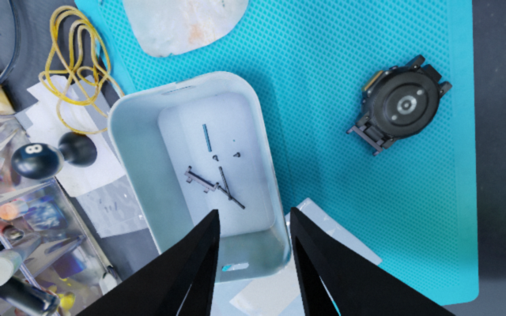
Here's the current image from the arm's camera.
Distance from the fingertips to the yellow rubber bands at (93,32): 6.3 inches.
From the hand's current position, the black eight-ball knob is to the left.
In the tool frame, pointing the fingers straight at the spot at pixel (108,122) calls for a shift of 3.2 inches to the left and 1.8 inches up.
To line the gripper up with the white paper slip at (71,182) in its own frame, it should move 6.0 inches to the left and 0.7 inches down.
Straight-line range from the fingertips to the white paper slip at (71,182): 6.6 inches.
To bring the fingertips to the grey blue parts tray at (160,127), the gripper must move 2.7 inches to the left, 1.2 inches up and 2.5 inches forward.
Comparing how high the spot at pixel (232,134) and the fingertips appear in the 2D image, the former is higher.
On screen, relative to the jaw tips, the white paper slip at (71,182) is higher.
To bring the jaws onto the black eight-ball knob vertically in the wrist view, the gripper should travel 0.8 inches up.
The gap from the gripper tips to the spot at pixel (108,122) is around 3.8 inches.
